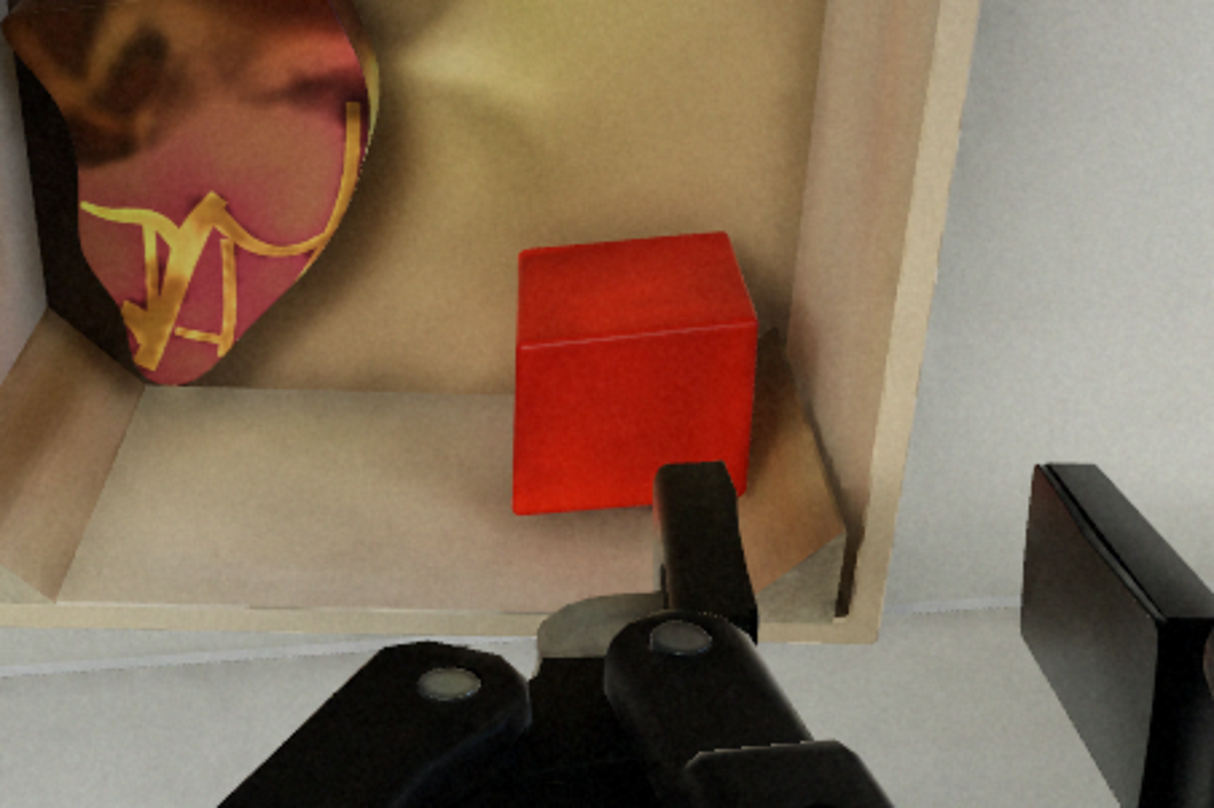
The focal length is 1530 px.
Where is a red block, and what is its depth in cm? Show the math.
Location: (624, 387)
Edges: (516, 373), (754, 373)
Size in pixels = 754 − 516 = 238 px
Real size ≈ 3.4 cm
Distance from the camera = focal length × real size ÷ size in pixels = 1530 × 3.4 ÷ 238 = 21.9 cm
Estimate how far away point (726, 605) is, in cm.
13.3
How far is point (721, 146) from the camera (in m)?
0.242
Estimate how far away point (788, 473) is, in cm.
22.3
